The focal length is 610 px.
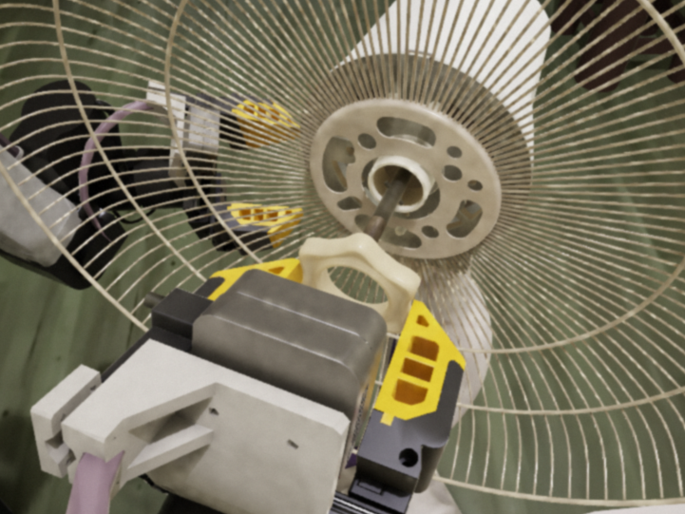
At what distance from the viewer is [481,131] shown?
0.277 metres

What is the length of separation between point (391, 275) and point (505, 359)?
41.02 inches

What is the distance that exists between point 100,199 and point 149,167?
53mm

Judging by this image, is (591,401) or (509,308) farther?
(509,308)

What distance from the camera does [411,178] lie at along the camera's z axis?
0.309 metres

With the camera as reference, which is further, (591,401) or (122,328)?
(122,328)

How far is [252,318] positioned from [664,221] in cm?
151.1

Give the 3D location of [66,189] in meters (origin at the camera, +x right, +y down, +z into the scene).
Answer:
(-0.223, -0.055, 0.498)

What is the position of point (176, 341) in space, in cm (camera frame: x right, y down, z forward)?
(-4.1, 2.1, 15.1)

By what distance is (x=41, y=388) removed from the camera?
118.0 cm

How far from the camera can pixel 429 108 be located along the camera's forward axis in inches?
10.40

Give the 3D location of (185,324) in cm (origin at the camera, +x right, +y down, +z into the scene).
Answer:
(-3.8, 1.6, 15.0)

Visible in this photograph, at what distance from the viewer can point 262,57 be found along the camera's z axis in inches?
11.10

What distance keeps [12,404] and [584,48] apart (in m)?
1.226

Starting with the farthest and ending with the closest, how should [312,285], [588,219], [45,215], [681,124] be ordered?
[681,124] > [588,219] > [45,215] > [312,285]

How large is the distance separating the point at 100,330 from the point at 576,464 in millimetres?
952

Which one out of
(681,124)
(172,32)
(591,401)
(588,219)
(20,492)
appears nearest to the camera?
(172,32)

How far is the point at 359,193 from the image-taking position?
314 mm

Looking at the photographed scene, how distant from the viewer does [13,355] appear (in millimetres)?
1222

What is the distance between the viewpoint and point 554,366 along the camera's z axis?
47.48 inches

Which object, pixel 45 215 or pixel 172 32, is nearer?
pixel 172 32

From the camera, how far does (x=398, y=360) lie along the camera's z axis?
0.710 ft

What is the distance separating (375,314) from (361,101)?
0.152 meters
